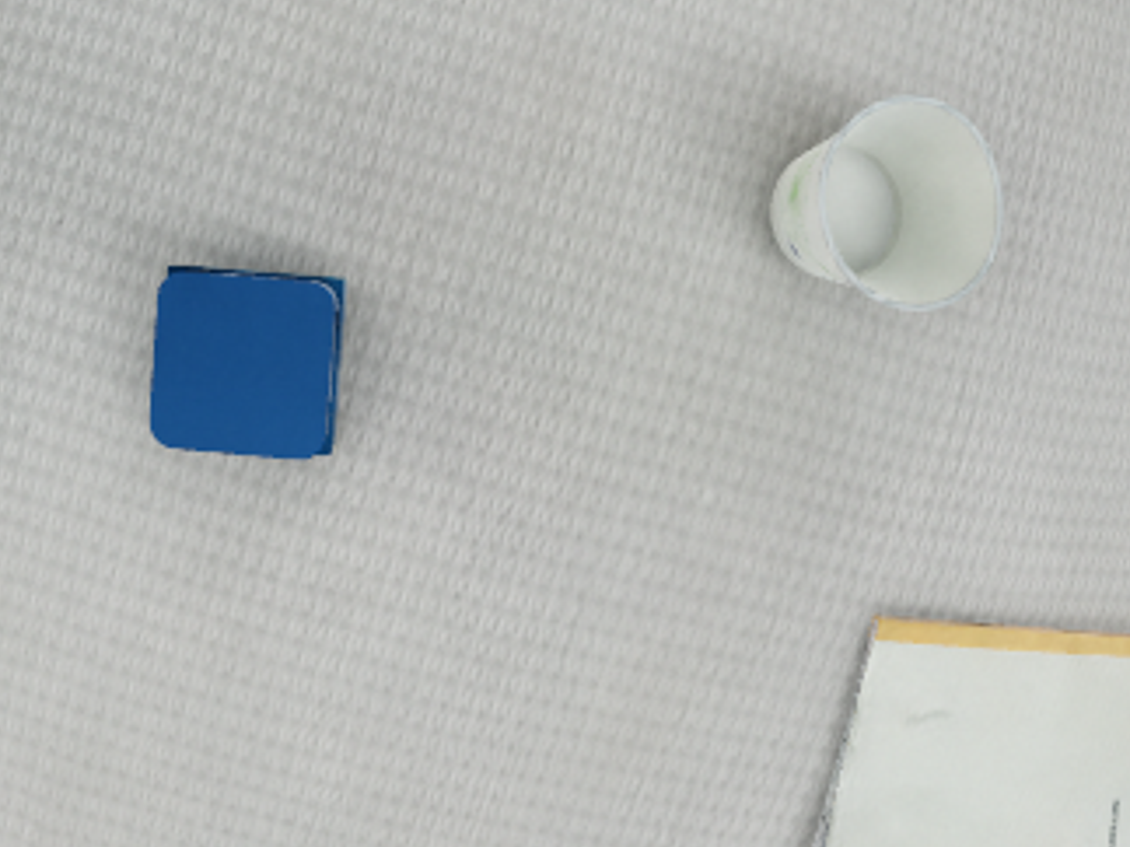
What's the distance from my viewpoint to the white notebook at pixel (914,820)? No need to be exact.
=> ~44cm
What's the distance from my viewpoint to the blue block at pixel (271,386)? No need to be exact.
=> ~38cm
What's the distance from my viewpoint to the white paper cup at pixel (879,197)? No need to be exact.
=> ~44cm
How wide is the blue block at pixel (271,386) from the gripper's point of view? No need to be exact.
=> ~6cm
